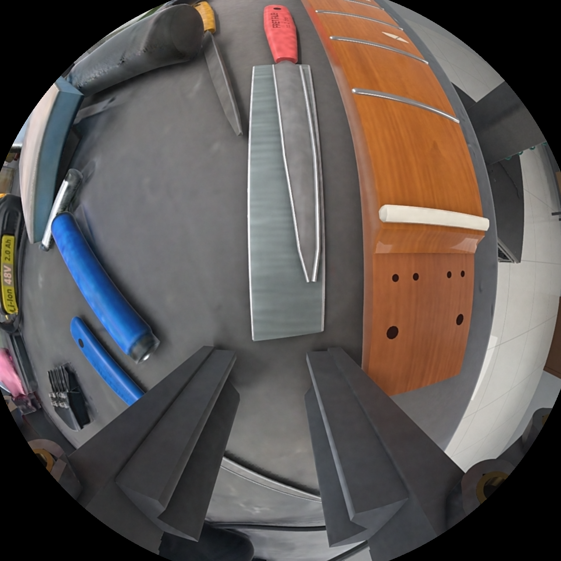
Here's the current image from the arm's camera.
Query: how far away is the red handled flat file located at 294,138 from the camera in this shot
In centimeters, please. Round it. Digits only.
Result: 6
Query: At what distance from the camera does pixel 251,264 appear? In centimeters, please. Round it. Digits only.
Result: 7
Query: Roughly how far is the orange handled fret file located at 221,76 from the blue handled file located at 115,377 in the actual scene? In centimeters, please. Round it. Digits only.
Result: 14
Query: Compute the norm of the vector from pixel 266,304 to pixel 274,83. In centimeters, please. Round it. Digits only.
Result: 9
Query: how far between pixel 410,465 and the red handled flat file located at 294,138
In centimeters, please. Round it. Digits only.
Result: 9
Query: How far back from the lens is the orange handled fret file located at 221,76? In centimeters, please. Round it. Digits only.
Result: 5
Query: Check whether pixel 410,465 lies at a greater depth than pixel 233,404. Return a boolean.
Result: false
